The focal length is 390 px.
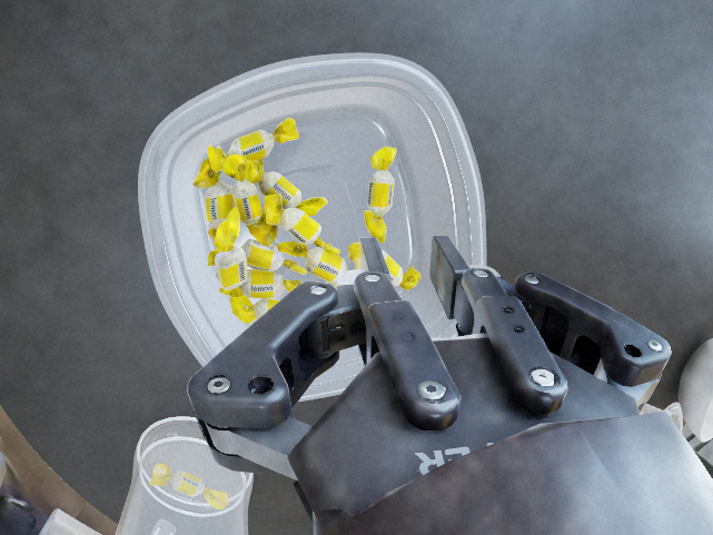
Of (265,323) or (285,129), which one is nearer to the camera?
(265,323)

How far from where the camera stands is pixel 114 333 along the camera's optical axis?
0.225 m

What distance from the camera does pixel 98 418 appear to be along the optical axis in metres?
0.236

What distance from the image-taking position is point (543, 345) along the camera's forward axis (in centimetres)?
8.6

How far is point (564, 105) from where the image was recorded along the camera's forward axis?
260 mm

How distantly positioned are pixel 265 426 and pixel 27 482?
5.644 ft

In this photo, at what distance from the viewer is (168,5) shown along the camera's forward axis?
0.182m

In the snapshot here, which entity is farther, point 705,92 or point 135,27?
point 705,92

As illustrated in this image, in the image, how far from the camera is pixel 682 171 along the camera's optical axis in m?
0.313

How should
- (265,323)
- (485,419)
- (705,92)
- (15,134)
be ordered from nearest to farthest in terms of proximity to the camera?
1. (485,419)
2. (265,323)
3. (15,134)
4. (705,92)

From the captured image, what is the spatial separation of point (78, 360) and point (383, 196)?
9.39 inches

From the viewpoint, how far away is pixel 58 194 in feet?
0.637

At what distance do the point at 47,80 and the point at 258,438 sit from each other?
25.3 centimetres

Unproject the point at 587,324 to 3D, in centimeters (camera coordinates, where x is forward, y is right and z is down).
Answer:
(10.4, 7.1, 1.7)

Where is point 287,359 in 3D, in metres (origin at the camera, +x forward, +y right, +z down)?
(0.104, -0.019, 0.025)

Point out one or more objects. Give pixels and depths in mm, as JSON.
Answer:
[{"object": "sweet", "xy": [384, 181], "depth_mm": 225}, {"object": "yellow wrapped candy", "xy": [263, 145], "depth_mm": 204}]

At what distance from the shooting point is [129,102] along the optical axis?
19.3 cm

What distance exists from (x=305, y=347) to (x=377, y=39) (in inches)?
7.75
